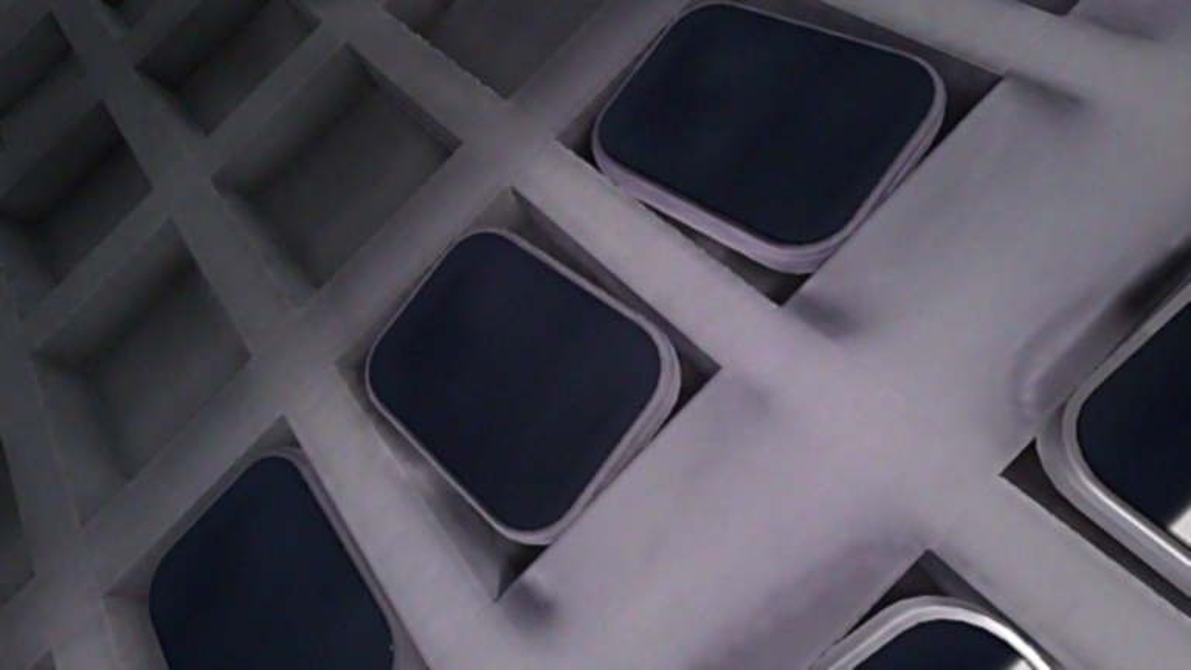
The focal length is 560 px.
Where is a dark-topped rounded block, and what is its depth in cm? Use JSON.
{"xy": [831, 145], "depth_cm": 8.0}
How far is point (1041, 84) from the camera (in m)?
0.073
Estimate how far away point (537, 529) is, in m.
0.075
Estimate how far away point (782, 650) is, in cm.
6.2
